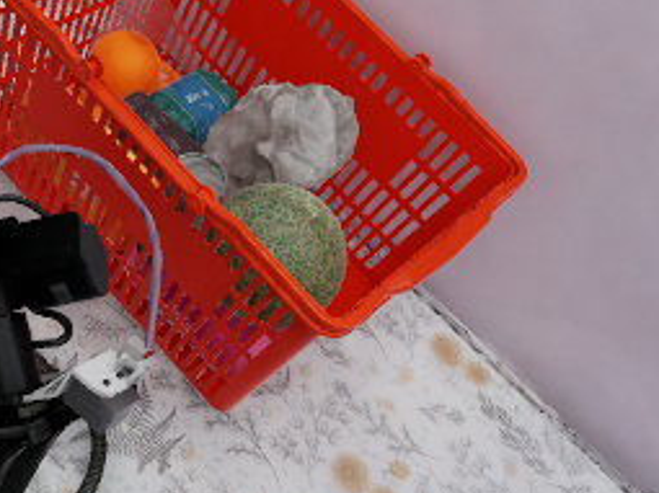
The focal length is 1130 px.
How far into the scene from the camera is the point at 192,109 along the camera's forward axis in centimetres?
114.4

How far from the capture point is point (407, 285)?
91.8 cm

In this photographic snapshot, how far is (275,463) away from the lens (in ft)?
3.491

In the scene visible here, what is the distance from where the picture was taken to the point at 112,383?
796 mm

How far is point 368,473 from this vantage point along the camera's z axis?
110.5cm

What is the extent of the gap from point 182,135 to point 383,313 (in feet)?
0.995

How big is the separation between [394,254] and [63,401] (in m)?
0.466

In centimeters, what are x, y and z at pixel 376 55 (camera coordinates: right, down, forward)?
(4.5, -18.8, 110.9)

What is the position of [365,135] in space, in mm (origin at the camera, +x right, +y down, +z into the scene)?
(36, -113, 1154)

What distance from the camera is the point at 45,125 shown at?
3.266 feet

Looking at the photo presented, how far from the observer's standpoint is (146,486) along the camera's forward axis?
0.992 m

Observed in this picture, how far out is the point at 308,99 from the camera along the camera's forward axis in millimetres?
1062

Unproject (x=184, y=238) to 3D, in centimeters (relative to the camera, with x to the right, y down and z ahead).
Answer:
(-12.2, -0.7, 94.2)

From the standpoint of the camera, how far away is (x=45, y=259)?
30.96 inches
